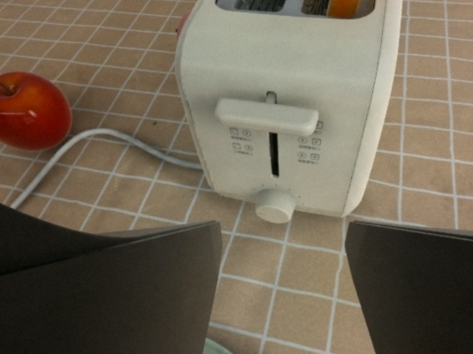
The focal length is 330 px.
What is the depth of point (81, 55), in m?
0.448
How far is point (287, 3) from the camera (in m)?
0.197
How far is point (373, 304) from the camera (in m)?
0.085
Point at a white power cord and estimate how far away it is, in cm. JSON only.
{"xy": [143, 146], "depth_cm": 34.1}
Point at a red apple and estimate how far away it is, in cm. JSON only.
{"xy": [40, 120], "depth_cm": 32.3}
